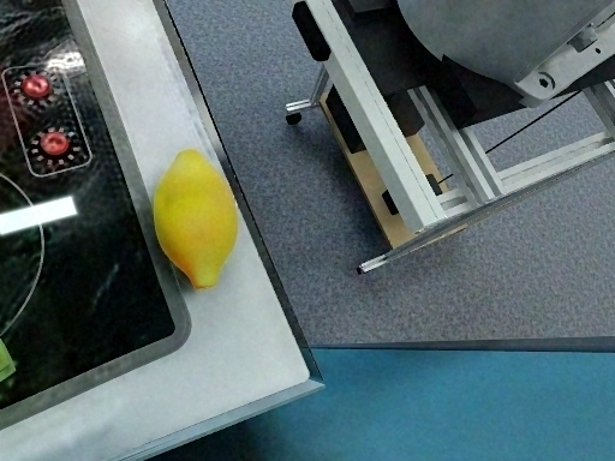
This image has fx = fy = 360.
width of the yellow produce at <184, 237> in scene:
3.8 centimeters
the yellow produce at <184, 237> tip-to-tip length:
6.8 centimeters
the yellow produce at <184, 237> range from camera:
15.9 centimeters
